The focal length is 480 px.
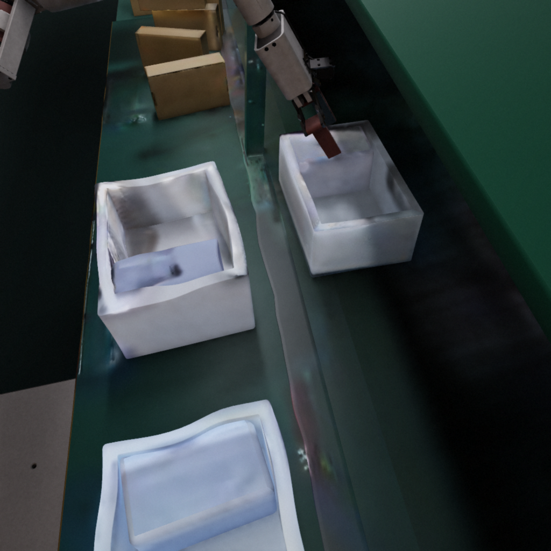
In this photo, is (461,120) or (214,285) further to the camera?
(214,285)

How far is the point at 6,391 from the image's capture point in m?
1.525

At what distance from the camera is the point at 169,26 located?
129.9 cm

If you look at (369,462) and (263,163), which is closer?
(369,462)

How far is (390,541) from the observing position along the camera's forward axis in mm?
548

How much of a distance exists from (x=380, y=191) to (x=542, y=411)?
17.17 inches

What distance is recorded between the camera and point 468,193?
0.255 meters

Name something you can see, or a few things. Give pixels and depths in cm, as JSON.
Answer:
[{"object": "packet", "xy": [202, 482], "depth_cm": 49.6}, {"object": "white box", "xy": [178, 206], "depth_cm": 84.8}]

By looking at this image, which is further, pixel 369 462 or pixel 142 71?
pixel 142 71

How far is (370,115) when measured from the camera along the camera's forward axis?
3.624 feet

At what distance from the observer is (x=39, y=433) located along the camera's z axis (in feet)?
3.348

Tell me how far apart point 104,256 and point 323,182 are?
0.407m

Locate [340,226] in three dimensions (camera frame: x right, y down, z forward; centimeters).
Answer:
(9.8, -7.3, 72.3)

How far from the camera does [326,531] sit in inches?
21.91

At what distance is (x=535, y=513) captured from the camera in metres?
0.561

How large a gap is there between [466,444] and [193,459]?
0.348 metres

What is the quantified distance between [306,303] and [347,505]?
30.4 centimetres

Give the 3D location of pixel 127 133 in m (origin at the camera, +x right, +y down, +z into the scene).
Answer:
(-0.338, -0.324, 1.097)
